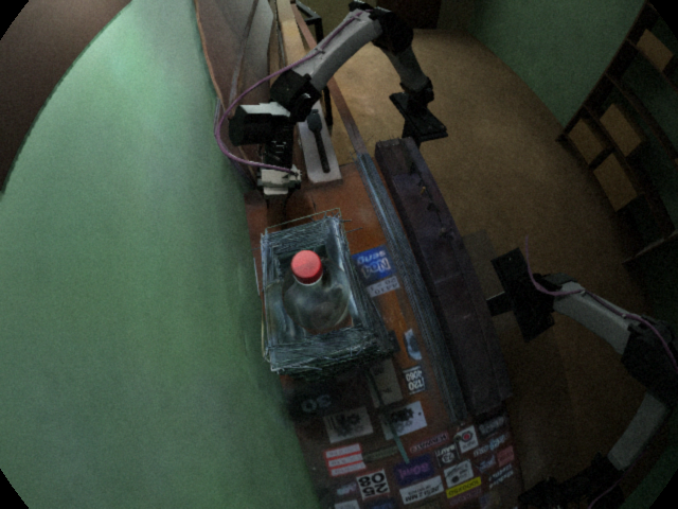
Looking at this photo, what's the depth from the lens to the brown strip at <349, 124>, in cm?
About 78.6 centimetres.

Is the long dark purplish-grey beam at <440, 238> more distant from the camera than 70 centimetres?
Nope

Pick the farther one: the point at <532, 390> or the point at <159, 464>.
The point at <532, 390> is the farther one.

